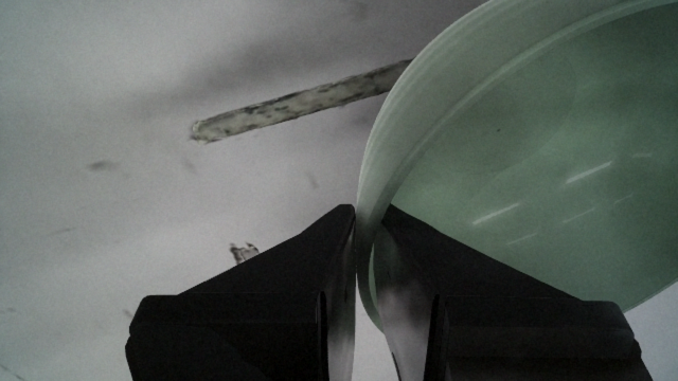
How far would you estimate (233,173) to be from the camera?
23.2 cm

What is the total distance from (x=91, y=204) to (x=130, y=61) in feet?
0.223

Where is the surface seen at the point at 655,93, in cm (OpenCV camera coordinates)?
(10.6, -3.2, 18.8)

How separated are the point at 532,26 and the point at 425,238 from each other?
1.92 inches

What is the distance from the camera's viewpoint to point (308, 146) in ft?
0.763

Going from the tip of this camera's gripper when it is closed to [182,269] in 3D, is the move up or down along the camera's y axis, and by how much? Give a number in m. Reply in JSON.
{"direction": "down", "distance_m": 0.031}

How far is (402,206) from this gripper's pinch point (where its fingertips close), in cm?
3.9

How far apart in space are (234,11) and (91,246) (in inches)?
4.83

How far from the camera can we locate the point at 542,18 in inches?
4.55

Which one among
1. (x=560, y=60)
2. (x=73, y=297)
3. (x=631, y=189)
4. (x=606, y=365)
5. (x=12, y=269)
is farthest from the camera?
(x=73, y=297)

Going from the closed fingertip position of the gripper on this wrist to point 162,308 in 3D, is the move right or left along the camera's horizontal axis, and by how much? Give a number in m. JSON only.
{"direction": "left", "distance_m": 0.033}

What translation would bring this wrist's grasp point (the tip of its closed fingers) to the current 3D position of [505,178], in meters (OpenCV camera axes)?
(0.056, -0.011, 0.052)

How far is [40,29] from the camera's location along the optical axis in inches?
6.89

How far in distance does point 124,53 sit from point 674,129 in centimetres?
18.7

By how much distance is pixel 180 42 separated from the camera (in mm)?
189

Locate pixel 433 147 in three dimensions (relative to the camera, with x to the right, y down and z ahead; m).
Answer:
(0.033, -0.015, 0.193)

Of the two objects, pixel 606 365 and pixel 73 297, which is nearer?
pixel 606 365

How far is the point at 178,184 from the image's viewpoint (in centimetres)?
23.0

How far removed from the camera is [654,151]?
19.9 centimetres

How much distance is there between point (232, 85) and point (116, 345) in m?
0.166

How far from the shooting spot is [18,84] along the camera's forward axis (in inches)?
7.29

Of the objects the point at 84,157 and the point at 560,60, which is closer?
the point at 560,60

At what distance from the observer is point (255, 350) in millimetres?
85

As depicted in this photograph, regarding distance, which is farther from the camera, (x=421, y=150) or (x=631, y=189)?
(x=631, y=189)

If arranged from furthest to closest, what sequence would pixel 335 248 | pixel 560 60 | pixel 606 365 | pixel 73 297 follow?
pixel 73 297 → pixel 560 60 → pixel 335 248 → pixel 606 365

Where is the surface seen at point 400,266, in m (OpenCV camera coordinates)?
(0.013, 0.015, 0.114)

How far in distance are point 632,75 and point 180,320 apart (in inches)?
6.68
